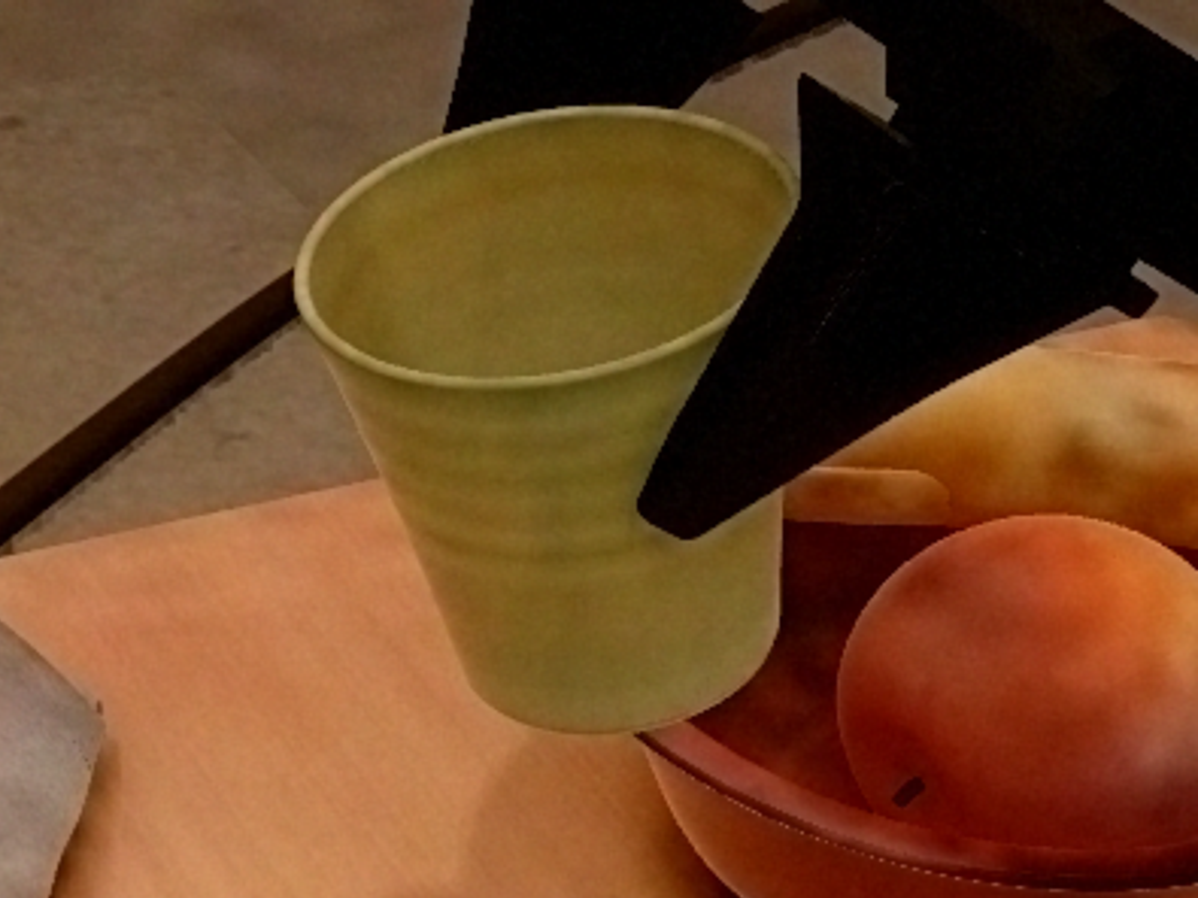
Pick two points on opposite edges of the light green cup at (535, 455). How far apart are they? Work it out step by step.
True span ≈ 9.8 cm
Edge pixels: (522, 724), (553, 109)
Span in the image = √((553 - 522)² + (724 - 109)²) = 616 px
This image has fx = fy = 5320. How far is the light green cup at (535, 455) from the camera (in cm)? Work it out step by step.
Distance = focal length × true span / span in the image = 5320 × 9.8 / 616 = 84.6 cm
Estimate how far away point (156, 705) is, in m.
1.004
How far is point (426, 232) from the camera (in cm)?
84.6
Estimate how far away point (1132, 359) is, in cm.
95.2
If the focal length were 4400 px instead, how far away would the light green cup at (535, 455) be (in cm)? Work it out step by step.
Distance = focal length × true span / span in the image = 4400 × 9.8 / 616 = 70.0 cm
